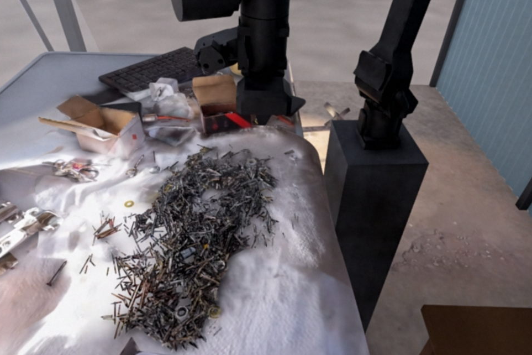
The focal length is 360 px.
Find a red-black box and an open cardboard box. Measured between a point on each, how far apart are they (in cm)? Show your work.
Red-black box: at (214, 102), depth ~ 68.0 cm
Open cardboard box: at (83, 114), depth ~ 58.1 cm
Difference in the image plane ~ 20.0 cm
Depth difference = 68.0 - 58.1 = 9.9 cm
Total distance = sqrt(difference in the image plane**2 + depth difference**2) = sqrt(20.0**2 + 9.9**2) = 22.3 cm
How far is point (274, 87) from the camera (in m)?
0.39
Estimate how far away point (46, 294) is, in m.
0.39
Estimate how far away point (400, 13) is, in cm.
50.1
